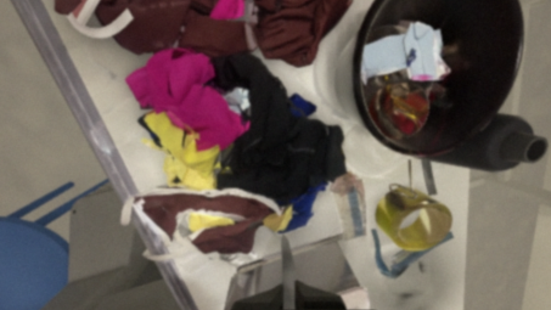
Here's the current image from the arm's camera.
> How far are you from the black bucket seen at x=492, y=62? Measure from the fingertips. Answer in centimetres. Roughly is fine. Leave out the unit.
28
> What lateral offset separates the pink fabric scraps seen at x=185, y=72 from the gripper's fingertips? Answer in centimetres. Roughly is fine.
left by 11
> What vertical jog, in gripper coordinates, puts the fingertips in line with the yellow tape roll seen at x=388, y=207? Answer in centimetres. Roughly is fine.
up by 4
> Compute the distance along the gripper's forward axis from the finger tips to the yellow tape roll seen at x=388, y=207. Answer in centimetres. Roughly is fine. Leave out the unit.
15
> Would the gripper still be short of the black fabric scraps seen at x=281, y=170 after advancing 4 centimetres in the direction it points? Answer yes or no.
Yes.
